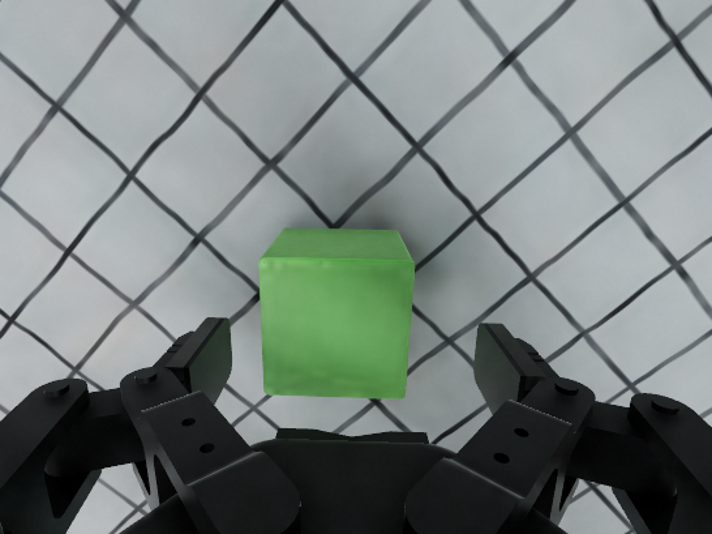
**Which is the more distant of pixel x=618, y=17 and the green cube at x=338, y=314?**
Pixel x=618, y=17.

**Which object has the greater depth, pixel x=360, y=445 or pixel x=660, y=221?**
Pixel x=660, y=221.

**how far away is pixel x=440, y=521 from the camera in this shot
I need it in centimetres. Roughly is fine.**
6 cm.

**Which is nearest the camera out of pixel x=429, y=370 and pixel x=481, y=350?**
Pixel x=481, y=350.

